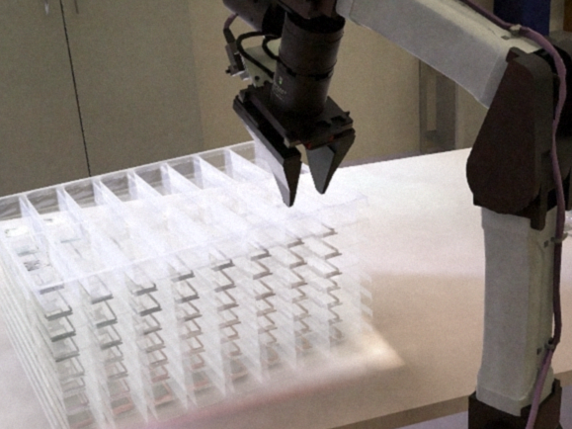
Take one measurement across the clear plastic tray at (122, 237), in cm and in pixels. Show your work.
Actual size: about 43.3 cm
Edge pixels: (3, 258), (339, 182)
Apparent size = sqrt((339 - 3)^2 + (258 - 182)^2) = 344 px
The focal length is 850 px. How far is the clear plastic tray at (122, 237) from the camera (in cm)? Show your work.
Distance = focal length * actual size / apparent size = 850 * 43.3 / 344 = 107.0 cm
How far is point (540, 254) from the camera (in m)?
0.72
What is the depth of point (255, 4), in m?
0.82
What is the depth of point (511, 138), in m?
0.66
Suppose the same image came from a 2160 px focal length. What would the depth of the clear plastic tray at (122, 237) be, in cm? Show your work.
Distance = focal length * actual size / apparent size = 2160 * 43.3 / 344 = 271.9 cm
